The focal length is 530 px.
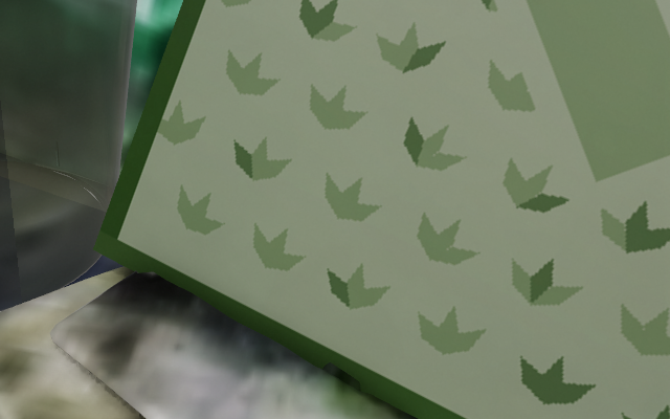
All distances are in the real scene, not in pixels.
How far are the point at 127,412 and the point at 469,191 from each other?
87 millimetres

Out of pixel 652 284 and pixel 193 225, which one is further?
pixel 193 225

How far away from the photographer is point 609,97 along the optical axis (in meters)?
0.107

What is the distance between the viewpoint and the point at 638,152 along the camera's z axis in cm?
10.6

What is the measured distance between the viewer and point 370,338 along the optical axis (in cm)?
12.2

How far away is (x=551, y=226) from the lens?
11.1 centimetres

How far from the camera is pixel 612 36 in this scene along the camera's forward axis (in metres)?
0.106

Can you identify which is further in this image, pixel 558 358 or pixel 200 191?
pixel 200 191

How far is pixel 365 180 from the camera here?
121mm

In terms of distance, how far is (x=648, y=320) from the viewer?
10.7 centimetres

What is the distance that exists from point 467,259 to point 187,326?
66mm

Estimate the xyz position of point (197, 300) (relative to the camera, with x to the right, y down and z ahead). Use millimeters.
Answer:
(-34, 22, 131)

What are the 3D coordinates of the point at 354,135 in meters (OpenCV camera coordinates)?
(0.004, -0.017, 0.121)

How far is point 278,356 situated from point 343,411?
0.019 m

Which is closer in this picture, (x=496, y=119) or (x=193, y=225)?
(x=496, y=119)

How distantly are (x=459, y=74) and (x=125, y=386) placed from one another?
0.097 m

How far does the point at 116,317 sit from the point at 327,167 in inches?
2.36

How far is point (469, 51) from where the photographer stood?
0.113m

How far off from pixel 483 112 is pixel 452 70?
0.036ft

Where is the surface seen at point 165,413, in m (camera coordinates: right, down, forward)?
(-0.035, 0.042, 0.111)

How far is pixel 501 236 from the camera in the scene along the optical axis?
0.113 m
